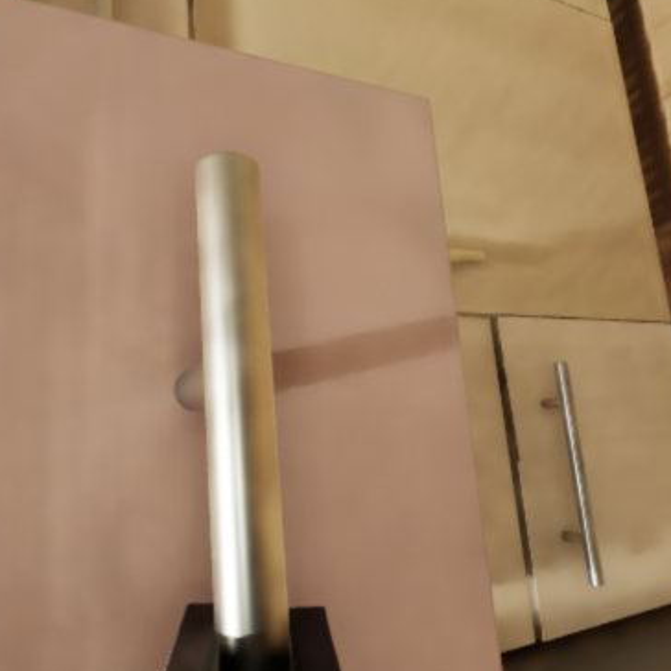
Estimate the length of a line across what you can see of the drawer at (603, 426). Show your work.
True size ~ 29.4 cm
Edges: (588, 320), (630, 615)
Size in pixels = sqrt((630 - 588)**2 + (615 - 320)**2) = 298 px
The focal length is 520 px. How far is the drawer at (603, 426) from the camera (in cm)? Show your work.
Depth = focal length * true size / size in pixels = 520 * 29.4 / 298 = 51.3 cm
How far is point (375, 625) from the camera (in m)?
0.12
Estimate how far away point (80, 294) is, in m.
0.11
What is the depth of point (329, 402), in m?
0.13
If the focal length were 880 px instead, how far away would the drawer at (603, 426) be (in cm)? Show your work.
Depth = focal length * true size / size in pixels = 880 * 29.4 / 298 = 86.8 cm
